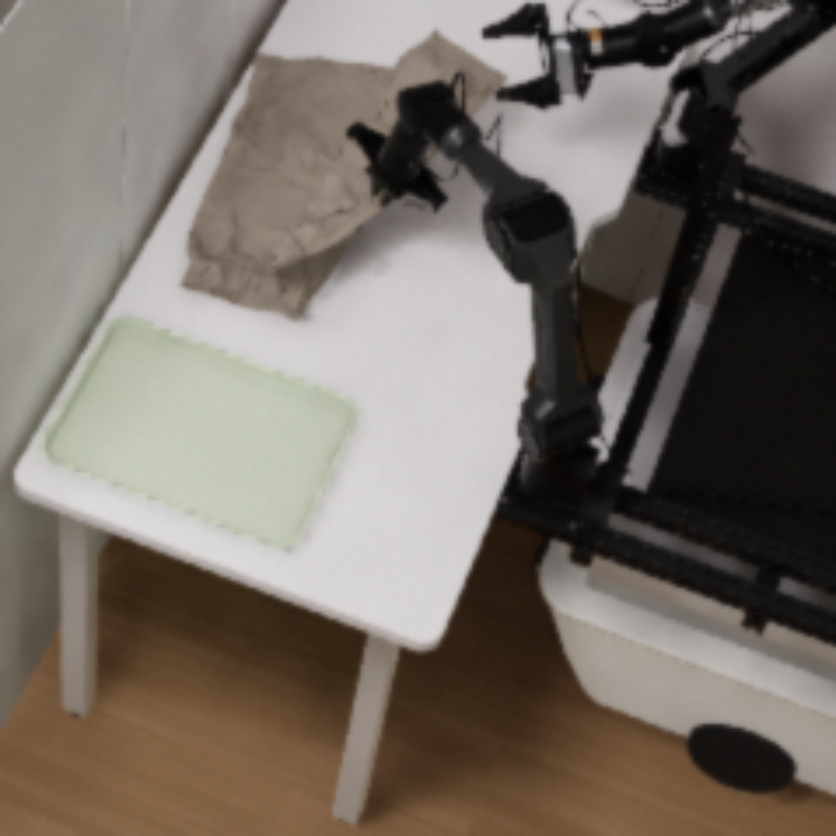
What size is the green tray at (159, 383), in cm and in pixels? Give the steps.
Real size ≈ 36.7 cm
Edges: (73, 381), (328, 479)
Size in pixels = √((328 - 73)² + (479 - 381)²) = 273 px
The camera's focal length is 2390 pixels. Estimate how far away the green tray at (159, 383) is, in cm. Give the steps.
Distance = focal length × real size / size in pixels = 2390 × 36.7 / 273 = 321.3 cm
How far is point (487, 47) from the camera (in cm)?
366.8
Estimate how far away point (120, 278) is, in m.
3.340
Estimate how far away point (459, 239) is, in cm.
342.7
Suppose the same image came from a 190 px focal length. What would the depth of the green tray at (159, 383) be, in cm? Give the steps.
Distance = focal length × real size / size in pixels = 190 × 36.7 / 273 = 25.5 cm
